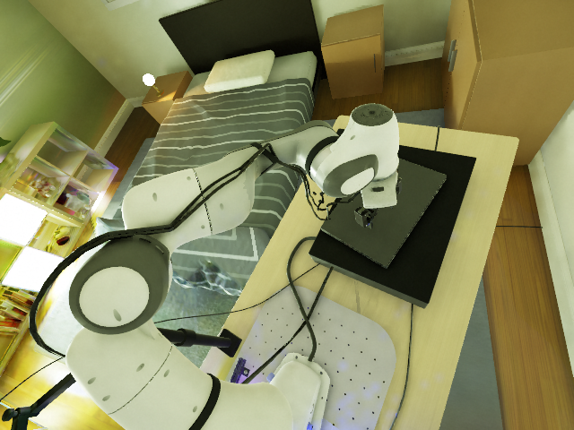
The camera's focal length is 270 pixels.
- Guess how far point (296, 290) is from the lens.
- about 88.4 cm
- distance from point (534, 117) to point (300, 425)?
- about 177.7 cm
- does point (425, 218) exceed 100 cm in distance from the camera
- no
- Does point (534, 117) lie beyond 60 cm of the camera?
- yes
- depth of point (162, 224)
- about 36.7 cm
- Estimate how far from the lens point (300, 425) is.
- about 62.5 cm
